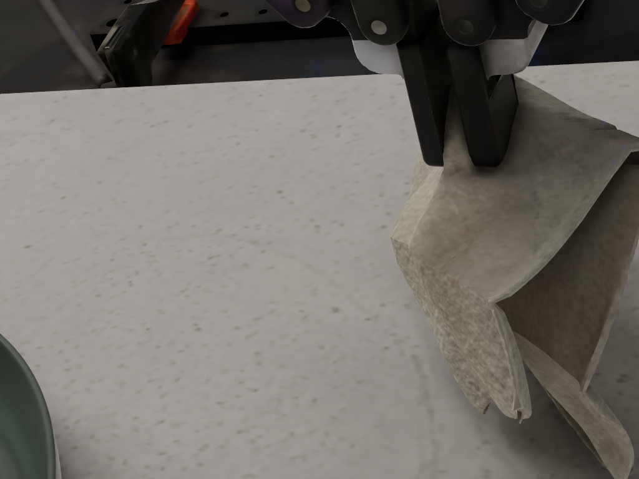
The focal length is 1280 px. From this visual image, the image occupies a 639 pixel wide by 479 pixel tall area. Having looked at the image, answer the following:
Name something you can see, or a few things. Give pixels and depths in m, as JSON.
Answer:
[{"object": "towel", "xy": [471, 249], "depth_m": 0.303}]

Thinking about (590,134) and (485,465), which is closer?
(590,134)

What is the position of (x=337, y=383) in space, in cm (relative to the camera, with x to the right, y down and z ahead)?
(0.6, 4.6, 40.6)

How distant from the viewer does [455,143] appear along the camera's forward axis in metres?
0.32

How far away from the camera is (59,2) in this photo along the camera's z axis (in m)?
0.86

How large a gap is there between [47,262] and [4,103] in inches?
5.30

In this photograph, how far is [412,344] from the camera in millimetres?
412

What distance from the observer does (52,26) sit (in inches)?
32.83

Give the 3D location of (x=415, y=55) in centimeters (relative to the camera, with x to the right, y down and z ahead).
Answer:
(2.3, -4.3, 30.1)

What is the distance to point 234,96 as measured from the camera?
556 millimetres

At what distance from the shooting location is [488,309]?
0.29 meters

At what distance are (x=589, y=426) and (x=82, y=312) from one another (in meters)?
0.21

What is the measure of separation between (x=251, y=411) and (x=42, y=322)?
0.10 metres

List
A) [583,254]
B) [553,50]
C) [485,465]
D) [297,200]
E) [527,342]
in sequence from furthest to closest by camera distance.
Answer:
1. [553,50]
2. [297,200]
3. [485,465]
4. [527,342]
5. [583,254]

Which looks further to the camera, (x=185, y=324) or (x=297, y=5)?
(x=185, y=324)

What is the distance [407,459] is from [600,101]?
184 millimetres

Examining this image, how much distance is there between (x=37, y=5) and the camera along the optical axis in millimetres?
864

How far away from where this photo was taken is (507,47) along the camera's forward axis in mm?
292
